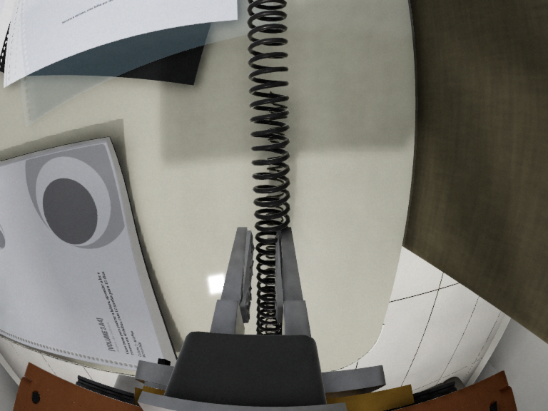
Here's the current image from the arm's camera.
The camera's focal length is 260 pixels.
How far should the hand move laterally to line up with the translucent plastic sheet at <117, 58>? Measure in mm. For the translucent plastic sheet at <117, 58>: 101 millimetres left.
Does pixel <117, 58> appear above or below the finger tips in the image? In the image, pixel <117, 58> is above the finger tips.
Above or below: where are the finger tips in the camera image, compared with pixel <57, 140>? In the camera image, the finger tips are below pixel <57, 140>.
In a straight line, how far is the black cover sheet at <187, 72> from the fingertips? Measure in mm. That's about 115 millimetres.
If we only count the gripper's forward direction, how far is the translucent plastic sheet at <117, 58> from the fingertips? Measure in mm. The translucent plastic sheet at <117, 58>: 83 millimetres.
